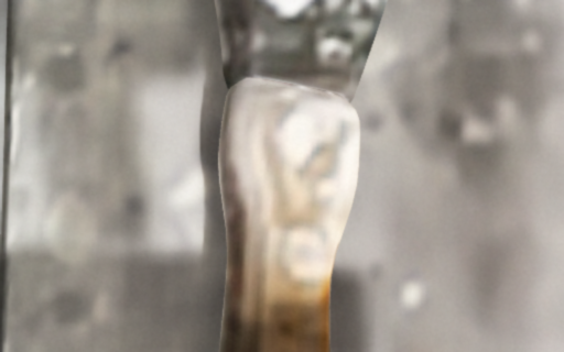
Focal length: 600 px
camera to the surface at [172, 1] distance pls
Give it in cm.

13.5 cm

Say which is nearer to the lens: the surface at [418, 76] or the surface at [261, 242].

the surface at [261, 242]

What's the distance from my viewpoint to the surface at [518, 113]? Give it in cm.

12.5 cm

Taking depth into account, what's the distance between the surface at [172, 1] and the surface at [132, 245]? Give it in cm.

5.5 cm

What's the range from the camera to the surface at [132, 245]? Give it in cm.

13.3 cm

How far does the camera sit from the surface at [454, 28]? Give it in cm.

13.2 cm

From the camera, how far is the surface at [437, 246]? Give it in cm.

13.3 cm

